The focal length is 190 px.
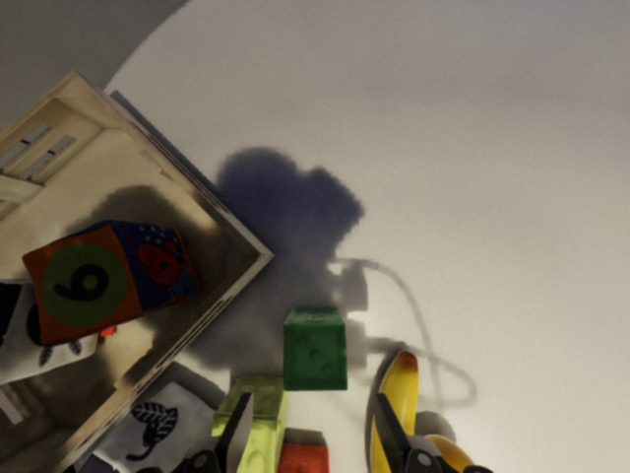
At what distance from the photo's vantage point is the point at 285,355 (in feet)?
0.525

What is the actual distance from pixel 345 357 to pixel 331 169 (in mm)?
199

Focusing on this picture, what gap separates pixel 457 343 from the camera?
0.209 metres

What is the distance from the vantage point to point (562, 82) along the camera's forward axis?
0.798 ft

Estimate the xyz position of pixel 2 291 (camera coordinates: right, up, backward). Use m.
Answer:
(-0.240, -0.042, -0.144)

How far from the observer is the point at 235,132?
0.241 meters

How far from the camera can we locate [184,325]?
0.165m

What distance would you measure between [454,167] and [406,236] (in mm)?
107

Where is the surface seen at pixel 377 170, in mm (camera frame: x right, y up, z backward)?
(78, 81, -233)

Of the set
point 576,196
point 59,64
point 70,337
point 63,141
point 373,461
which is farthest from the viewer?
point 63,141

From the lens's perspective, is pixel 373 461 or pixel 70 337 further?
pixel 373 461

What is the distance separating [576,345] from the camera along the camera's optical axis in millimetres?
207

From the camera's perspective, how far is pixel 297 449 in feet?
0.639

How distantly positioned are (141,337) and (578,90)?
0.614 meters

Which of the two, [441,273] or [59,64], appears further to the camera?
[59,64]

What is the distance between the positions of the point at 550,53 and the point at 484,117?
132 millimetres

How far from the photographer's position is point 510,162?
23.2cm
